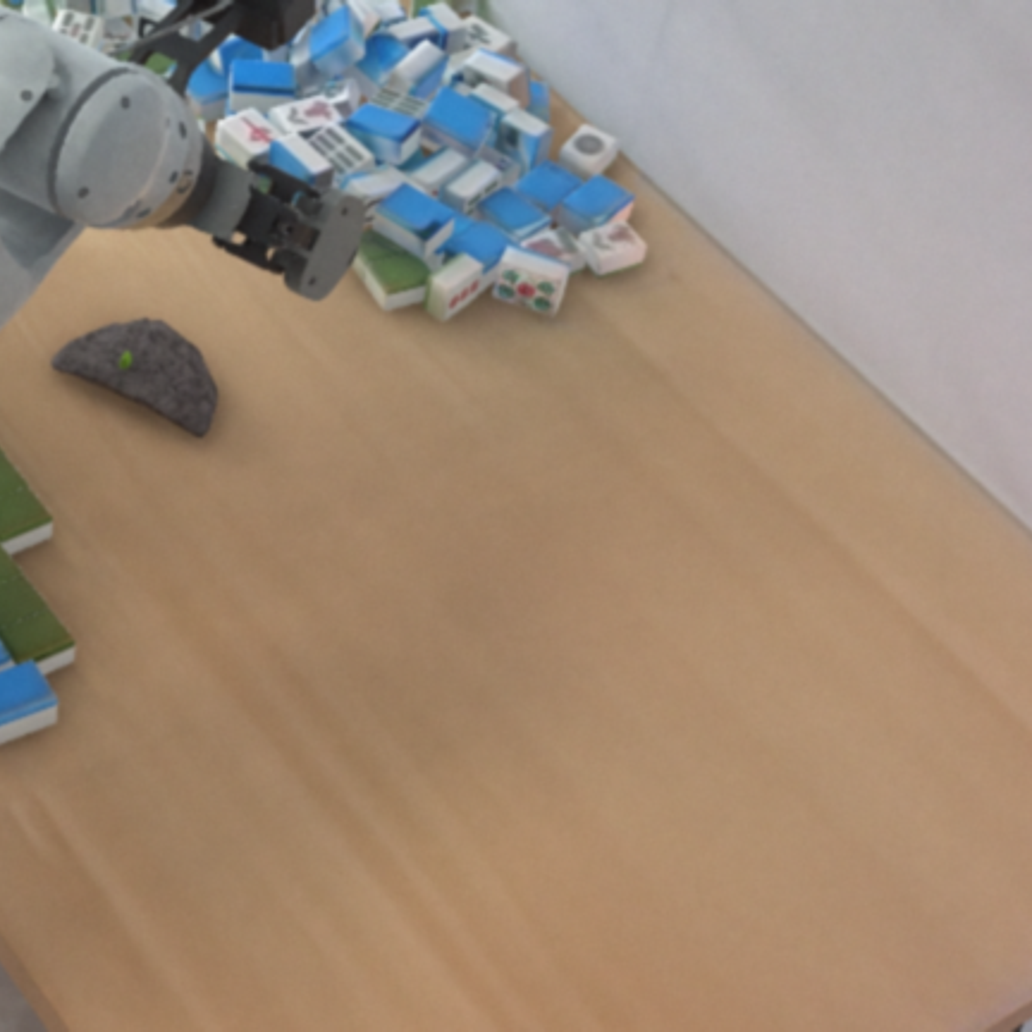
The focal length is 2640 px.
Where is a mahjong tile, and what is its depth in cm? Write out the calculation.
Location: (519, 283)
Endpoints: (497, 268), (563, 290)
Apparent size = √((563 − 497)² + (290 − 268)²) = 70 px
Real size ≈ 4.5 cm
Distance from the camera = focal length × real size ÷ apparent size = 2640 × 4.5 ÷ 70 = 169.7 cm
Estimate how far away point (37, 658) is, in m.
1.45
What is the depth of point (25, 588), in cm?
148.2
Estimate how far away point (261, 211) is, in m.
1.34
